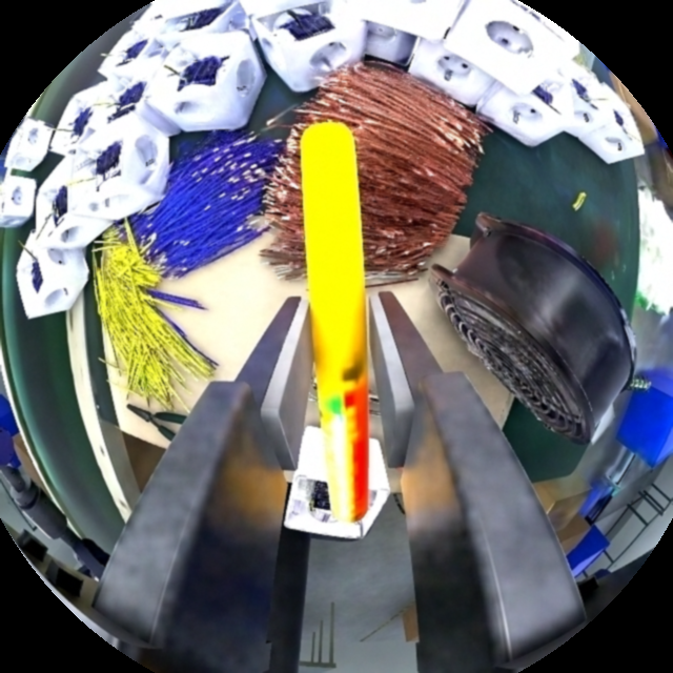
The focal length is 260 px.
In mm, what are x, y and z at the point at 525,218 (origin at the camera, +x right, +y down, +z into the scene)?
(193, -121, 202)

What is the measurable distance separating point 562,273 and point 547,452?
0.33 m

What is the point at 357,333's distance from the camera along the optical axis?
0.07 metres

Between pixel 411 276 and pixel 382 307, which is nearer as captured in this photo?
pixel 382 307

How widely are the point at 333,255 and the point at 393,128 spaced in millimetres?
163

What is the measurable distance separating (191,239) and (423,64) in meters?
0.27

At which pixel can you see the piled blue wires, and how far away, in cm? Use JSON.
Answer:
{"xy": [224, 194], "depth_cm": 18.9}

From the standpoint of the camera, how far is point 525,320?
0.09 meters

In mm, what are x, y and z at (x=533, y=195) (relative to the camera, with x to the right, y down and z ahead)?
(209, -150, 195)

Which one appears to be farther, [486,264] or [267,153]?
[267,153]

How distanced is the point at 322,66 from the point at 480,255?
0.722 ft

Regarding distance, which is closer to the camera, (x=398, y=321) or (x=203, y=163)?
(x=398, y=321)

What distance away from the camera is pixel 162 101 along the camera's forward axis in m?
0.12

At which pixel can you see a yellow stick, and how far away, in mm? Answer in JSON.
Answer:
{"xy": [343, 297], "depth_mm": 71}

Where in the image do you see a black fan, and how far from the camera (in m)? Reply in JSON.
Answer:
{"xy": [566, 315], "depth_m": 0.087}

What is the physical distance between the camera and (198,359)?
0.23 metres

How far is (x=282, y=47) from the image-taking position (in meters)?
0.11

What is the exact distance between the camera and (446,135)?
152 millimetres

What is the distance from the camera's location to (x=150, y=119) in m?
0.14

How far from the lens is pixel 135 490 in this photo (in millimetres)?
337

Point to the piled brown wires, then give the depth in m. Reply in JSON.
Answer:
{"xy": [359, 92], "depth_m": 0.150}
